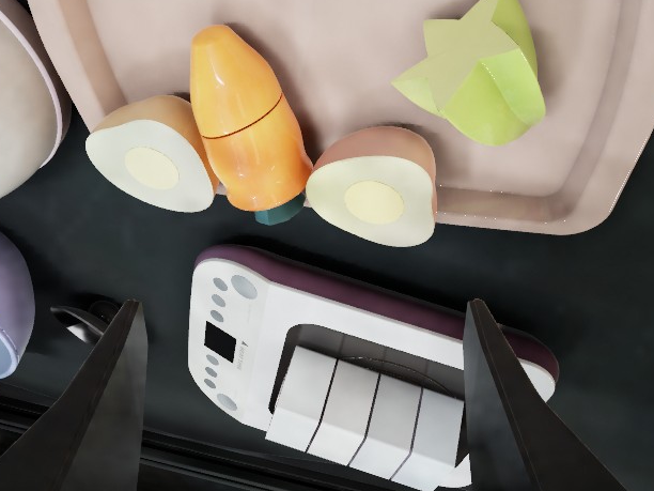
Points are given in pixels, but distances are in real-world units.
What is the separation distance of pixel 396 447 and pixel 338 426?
0.03 meters

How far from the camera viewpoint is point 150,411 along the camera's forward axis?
562 millimetres

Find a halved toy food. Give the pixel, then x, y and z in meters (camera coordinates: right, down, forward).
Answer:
(386, 182), at (0.022, -0.023, 0.273)

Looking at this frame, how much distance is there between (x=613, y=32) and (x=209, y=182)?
15.6 cm

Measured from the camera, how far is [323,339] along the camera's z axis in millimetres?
362

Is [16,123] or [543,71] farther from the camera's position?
[16,123]

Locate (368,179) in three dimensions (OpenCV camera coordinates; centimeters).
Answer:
(1.5, -2.4, 27.4)

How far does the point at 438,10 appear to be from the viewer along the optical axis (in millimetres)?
249

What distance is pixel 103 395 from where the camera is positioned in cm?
12.5

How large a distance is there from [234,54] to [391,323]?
142 millimetres

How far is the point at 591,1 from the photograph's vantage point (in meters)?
0.23

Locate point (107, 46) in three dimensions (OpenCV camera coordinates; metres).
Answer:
(-0.087, -0.079, 0.297)

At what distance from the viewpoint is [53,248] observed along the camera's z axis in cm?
42.4

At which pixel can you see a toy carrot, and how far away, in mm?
(253,172), 276 mm

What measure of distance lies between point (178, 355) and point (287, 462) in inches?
5.76

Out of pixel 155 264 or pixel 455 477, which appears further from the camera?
pixel 455 477

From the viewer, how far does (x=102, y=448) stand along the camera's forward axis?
0.12 meters

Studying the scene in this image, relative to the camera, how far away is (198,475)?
58.6 centimetres
